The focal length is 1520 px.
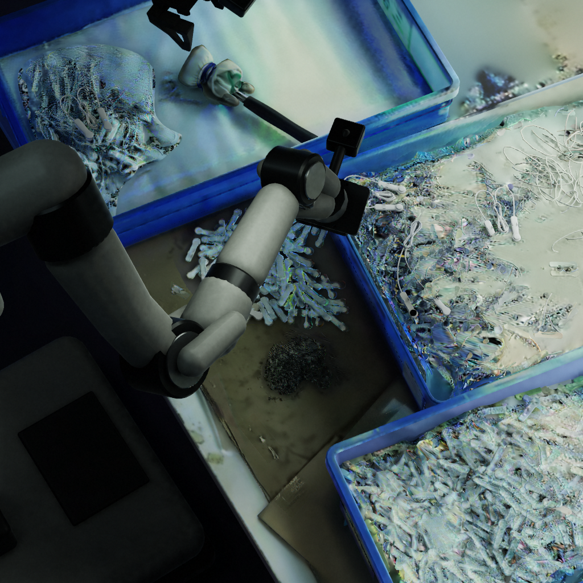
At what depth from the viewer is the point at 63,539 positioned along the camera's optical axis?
2.537 meters

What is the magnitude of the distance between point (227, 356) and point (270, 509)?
23.2 centimetres

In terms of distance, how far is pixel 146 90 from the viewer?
7.485 feet

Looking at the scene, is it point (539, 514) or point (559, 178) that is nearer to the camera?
point (539, 514)

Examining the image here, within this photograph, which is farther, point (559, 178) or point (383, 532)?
point (559, 178)

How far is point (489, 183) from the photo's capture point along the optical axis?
2.177 m

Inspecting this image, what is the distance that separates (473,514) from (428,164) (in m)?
0.538

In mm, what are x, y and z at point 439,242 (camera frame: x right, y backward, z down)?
(208, -2129, -68)

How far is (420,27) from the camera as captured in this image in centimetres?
225.8

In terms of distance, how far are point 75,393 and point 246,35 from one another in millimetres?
721

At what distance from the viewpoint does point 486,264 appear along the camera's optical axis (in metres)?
2.105

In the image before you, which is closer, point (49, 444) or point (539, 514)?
point (539, 514)

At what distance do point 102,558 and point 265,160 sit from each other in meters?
0.977

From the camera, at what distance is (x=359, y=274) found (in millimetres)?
2111

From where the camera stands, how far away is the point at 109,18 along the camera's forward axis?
93.02 inches

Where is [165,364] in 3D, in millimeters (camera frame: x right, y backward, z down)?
(-136, -1646, 79)

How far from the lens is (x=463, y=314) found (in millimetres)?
2066

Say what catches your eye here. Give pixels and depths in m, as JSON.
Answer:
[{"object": "brown cardboard sheet", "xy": [259, 432], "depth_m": 2.060}, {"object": "blue bin", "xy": [558, 370], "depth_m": 2.019}, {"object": "pale plastic sticks", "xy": [497, 469], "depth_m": 1.966}]
